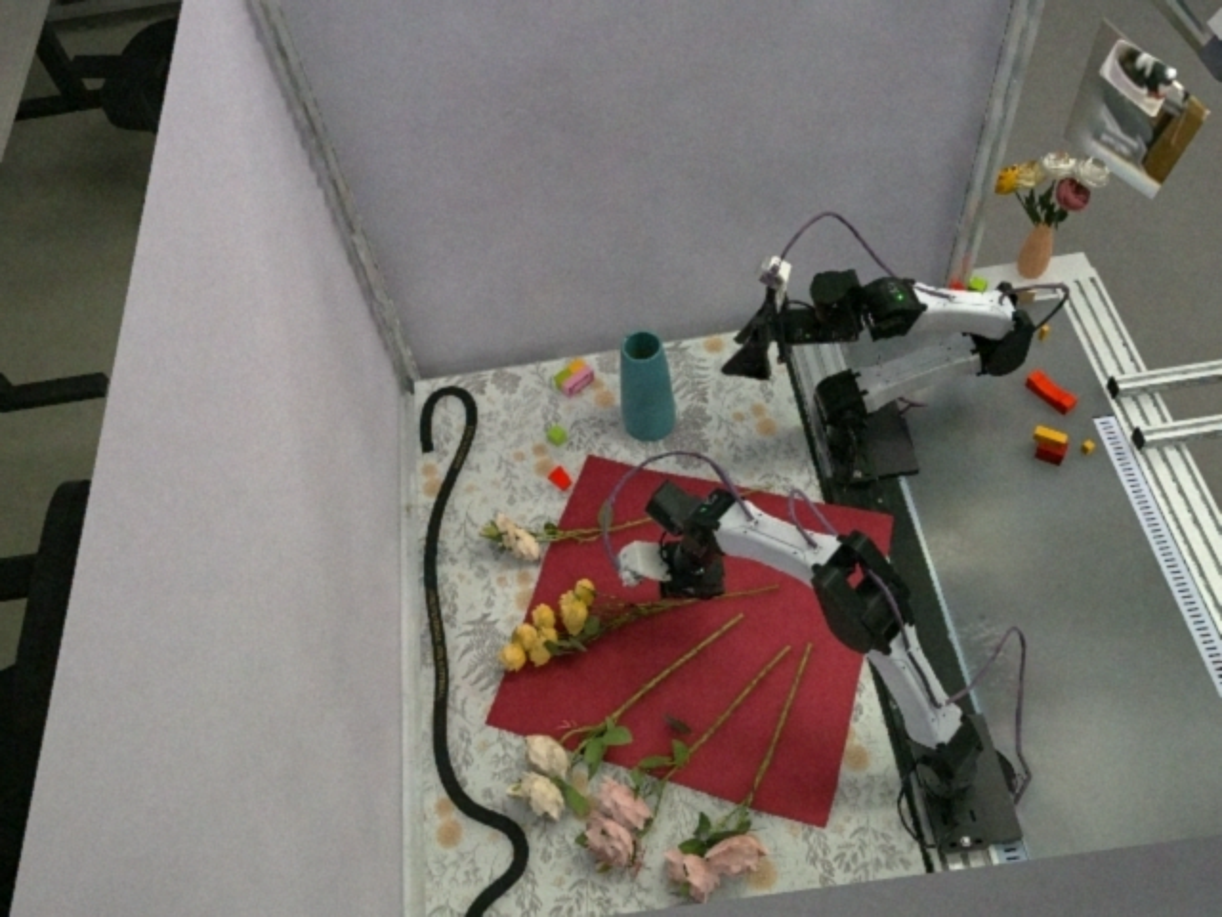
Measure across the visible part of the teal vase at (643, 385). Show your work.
True span ≈ 8.8 cm
Edge pixels: (620, 387), (671, 384)
Span in pixels = √((671 - 620)² + (387 - 384)²) = 51 px
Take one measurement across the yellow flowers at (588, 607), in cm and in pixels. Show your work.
True span ≈ 9.6 cm
Edge pixels: (576, 580), (601, 635)
Span in pixels = √((601 - 576)² + (635 - 580)²) = 60 px
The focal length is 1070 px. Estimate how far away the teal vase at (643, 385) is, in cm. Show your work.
Distance = focal length × true span / span in pixels = 1070 × 8.8 / 51 = 184.6 cm
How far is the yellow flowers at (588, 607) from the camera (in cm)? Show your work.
Distance = focal length × true span / span in pixels = 1070 × 9.6 / 60 = 171.2 cm
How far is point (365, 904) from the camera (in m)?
1.350
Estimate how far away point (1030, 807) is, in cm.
151.8
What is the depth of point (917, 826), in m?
1.531
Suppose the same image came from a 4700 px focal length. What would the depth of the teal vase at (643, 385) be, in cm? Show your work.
Distance = focal length × true span / span in pixels = 4700 × 8.8 / 51 = 811.0 cm
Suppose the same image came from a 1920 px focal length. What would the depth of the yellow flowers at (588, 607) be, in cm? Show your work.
Distance = focal length × true span / span in pixels = 1920 × 9.6 / 60 = 307.2 cm
